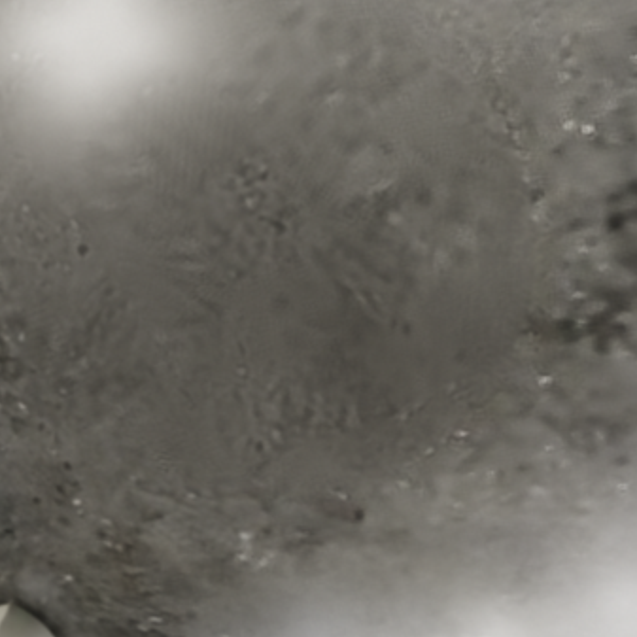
In the actual world, point 481,367 is how far from point 152,458? -> That's roughly 0.118 m.
In the actual world, point 86,445 is how far from point 416,530? -> That's roughly 0.124 m.
In the actual world, point 384,403 is how far from point 420,210? -> That's roughly 0.063 m.
